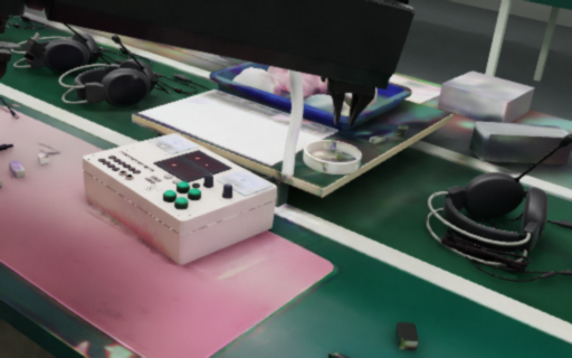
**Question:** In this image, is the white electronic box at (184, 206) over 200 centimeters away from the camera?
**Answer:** no

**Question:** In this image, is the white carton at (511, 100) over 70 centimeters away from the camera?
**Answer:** yes

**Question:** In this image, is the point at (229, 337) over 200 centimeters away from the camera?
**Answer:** no

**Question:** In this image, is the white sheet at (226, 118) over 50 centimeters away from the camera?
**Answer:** yes

